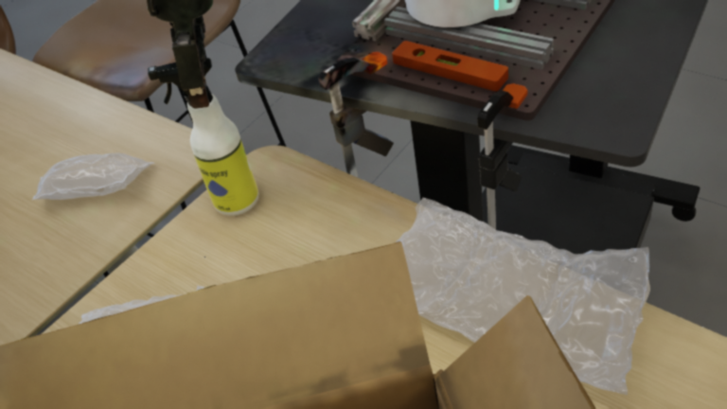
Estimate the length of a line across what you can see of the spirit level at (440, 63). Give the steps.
Real span ~ 16.9 cm
Edge pixels: (392, 51), (507, 80)
Span in the image = sqrt((507 - 392)**2 + (80 - 51)**2) = 119 px
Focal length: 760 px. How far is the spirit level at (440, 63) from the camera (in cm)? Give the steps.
Distance from the camera = focal length * real span / span in the image = 760 * 16.9 / 119 = 107.9 cm
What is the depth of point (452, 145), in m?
1.113
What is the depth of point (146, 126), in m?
1.293
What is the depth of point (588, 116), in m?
0.963
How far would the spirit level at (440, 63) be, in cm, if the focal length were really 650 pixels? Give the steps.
Distance from the camera = focal length * real span / span in the image = 650 * 16.9 / 119 = 92.3 cm
